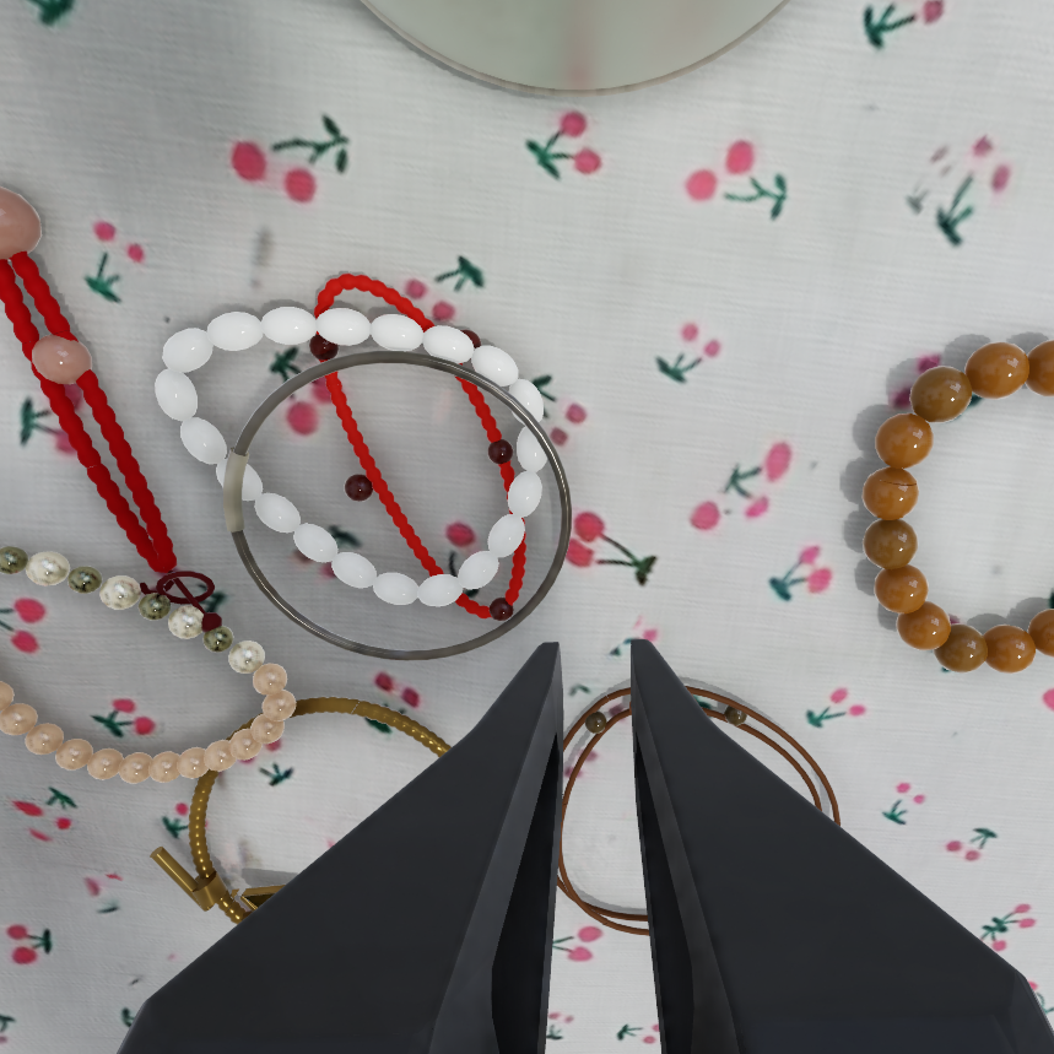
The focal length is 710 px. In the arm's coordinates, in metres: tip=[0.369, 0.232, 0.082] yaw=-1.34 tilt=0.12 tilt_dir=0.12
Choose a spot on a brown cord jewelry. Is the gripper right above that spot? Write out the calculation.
Brown cord jewelry: at (592, 722)
Spot straight below the gripper: (593, 569)
Offset right in the image ~ -0.001 m
Offset up in the image ~ -0.036 m
Image right, in the arm's axes = (cos(yaw), sin(yaw)) = (cos(-1.34), sin(-1.34)) = (0.229, -0.973)
Image up, in the arm's axes = (-sin(yaw), cos(yaw)) = (0.973, 0.229)
Move = offset right * image right + offset up * image up = -0.001 * (0.229, -0.973) + (-0.036) * (0.973, 0.229) = (-0.035, -0.007) m
New position = tip + move = (0.369, 0.232) + (-0.035, -0.007) = (0.334, 0.225) m
Distance to move = sqrt((-0.035)**2 + (-0.007)**2) = 0.036 m
Lined up (within 0.02 m)? 0.036 >= 0.02, so no
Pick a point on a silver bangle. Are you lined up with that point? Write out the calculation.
Silver bangle: at (234, 475)
Spot straight below the gripper: (593, 569)
Offset right in the image ~ -0.067 m
Offset up in the image ~ 0.027 m
Image right, in the arm's axes = (cos(yaw), sin(yaw)) = (cos(-1.34), sin(-1.34)) = (0.229, -0.973)
Image up, in the arm's axes = (-sin(yaw), cos(yaw)) = (0.973, 0.229)
Move = offset right * image right + offset up * image up = -0.067 * (0.229, -0.973) + 0.027 * (0.973, 0.229) = (0.011, 0.071) m
New position = tip + move = (0.369, 0.232) + (0.011, 0.071) = (0.380, 0.303) m
Distance to move = sqrt(0.011**2 + 0.071**2) = 0.072 m
Lined up (within 0.02 m)? 0.072 >= 0.02, so no
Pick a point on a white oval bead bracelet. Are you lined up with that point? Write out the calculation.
White oval bead bracelet: at (302, 323)
Spot straight below the gripper: (593, 569)
Offset right in the image ~ -0.050 m
Offset up in the image ~ 0.053 m
Image right, in the arm's axes = (cos(yaw), sin(yaw)) = (cos(-1.34), sin(-1.34)) = (0.229, -0.973)
Image up, in the arm's axes = (-sin(yaw), cos(yaw)) = (0.973, 0.229)
Move = offset right * image right + offset up * image up = -0.050 * (0.229, -0.973) + 0.053 * (0.973, 0.229) = (0.040, 0.061) m
New position = tip + move = (0.369, 0.232) + (0.040, 0.061) = (0.409, 0.293) m
Distance to move = sqrt(0.040**2 + 0.061**2) = 0.073 m
Lined up (within 0.02 m)? 0.073 >= 0.02, so no
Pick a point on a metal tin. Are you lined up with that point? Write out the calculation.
Metal tin: at (546, 9)
Spot straight below the gripper: (593, 569)
Offset right in the image ~ -0.003 m
Offset up in the image ~ 0.091 m
Image right, in the arm's axes = (cos(yaw), sin(yaw)) = (cos(-1.34), sin(-1.34)) = (0.229, -0.973)
Image up, in the arm's axes = (-sin(yaw), cos(yaw)) = (0.973, 0.229)
Move = offset right * image right + offset up * image up = -0.003 * (0.229, -0.973) + 0.091 * (0.973, 0.229) = (0.088, 0.024) m
New position = tip + move = (0.369, 0.232) + (0.088, 0.024) = (0.457, 0.256) m
Distance to move = sqrt(0.088**2 + 0.024**2) = 0.091 m
Lined up (within 0.02 m)? 0.091 >= 0.02, so no
